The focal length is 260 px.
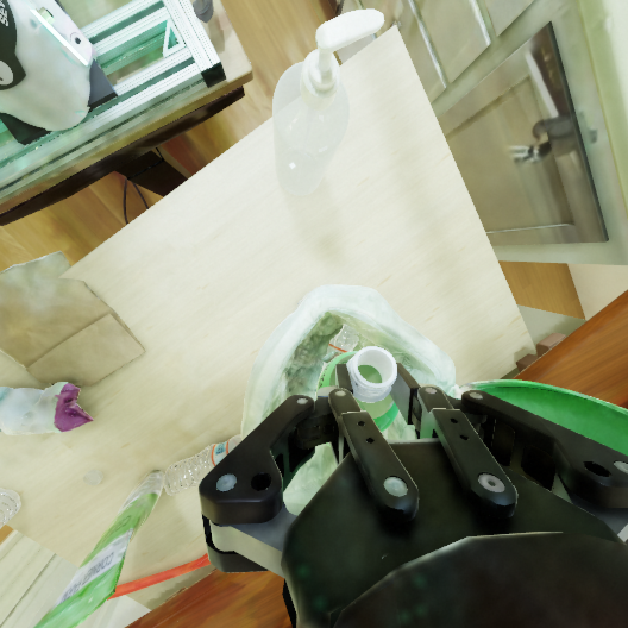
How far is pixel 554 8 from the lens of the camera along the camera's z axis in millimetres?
492

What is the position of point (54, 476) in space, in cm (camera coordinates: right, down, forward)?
(-47.7, 30.2, 48.1)

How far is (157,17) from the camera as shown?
0.42 metres

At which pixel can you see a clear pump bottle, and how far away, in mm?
(305, 156), 248 mm

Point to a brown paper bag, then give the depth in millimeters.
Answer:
(76,334), 427 millimeters

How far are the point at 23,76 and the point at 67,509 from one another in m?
0.70

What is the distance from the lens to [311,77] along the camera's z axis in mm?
190

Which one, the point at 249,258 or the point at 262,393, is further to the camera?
the point at 249,258

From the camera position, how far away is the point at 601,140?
0.54 m

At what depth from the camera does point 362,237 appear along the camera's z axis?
1.470ft

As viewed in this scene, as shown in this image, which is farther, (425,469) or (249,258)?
(249,258)

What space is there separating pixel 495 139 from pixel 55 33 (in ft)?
3.10

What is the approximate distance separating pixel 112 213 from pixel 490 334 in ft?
4.91

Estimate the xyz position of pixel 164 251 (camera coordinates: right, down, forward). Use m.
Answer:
(-0.234, -0.096, 0.419)

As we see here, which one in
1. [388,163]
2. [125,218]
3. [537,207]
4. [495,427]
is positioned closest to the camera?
[495,427]

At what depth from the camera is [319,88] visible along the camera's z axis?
194mm

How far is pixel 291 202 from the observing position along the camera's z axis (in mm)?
424

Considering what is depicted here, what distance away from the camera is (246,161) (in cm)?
40.4

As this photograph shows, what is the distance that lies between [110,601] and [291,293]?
1.08 meters
